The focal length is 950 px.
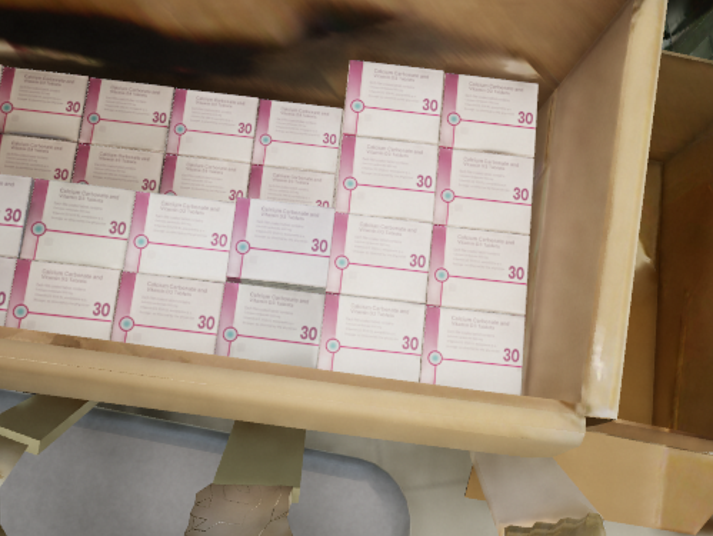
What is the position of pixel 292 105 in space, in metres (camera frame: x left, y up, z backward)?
(0.047, 0.120, -0.701)

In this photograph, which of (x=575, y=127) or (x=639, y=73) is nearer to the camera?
(x=639, y=73)

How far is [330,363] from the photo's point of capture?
1.875ft

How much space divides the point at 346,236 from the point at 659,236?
723 millimetres

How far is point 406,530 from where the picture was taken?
0.862m

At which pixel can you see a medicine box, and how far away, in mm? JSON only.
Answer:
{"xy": [53, 233], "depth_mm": 578}

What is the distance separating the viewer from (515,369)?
0.577m

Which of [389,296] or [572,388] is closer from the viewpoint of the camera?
[572,388]

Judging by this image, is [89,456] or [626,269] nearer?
[626,269]

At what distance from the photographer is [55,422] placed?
58.4cm

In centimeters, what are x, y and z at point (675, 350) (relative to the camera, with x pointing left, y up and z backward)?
(-37.0, -9.6, -110.2)

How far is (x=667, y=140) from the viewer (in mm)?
1146

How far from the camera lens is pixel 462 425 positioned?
43.8cm

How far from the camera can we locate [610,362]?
17.47 inches

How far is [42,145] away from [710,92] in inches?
26.94

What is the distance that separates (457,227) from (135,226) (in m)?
0.198

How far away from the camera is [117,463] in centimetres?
85.2

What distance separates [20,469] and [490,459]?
1.430 ft
